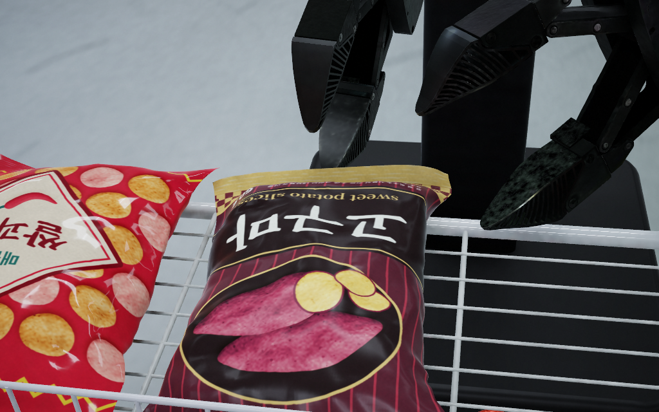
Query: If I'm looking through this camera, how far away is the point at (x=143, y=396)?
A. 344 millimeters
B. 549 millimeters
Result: A.
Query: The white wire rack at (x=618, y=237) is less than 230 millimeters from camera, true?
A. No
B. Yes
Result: A.
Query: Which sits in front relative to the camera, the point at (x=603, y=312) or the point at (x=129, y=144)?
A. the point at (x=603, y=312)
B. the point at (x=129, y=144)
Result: A.
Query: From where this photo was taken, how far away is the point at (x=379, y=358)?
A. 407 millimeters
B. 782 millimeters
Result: A.
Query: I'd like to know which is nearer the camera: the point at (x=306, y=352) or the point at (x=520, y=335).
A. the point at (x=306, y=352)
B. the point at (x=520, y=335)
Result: A.
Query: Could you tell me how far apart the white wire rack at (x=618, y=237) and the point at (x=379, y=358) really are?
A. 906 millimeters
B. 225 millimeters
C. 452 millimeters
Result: B.
